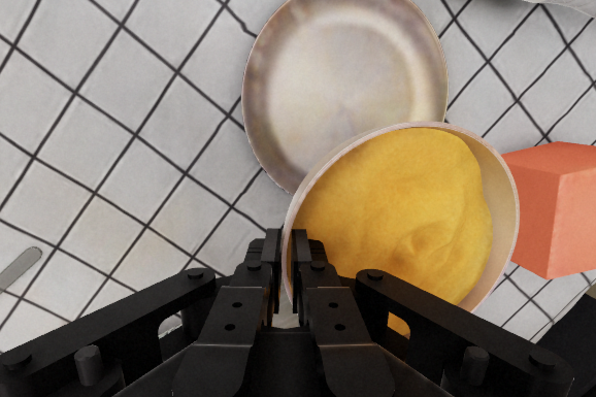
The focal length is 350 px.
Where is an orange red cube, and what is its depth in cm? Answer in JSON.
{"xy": [569, 224], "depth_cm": 21.1}
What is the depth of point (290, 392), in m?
0.069
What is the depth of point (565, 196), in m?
0.203
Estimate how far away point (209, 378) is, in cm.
6.0
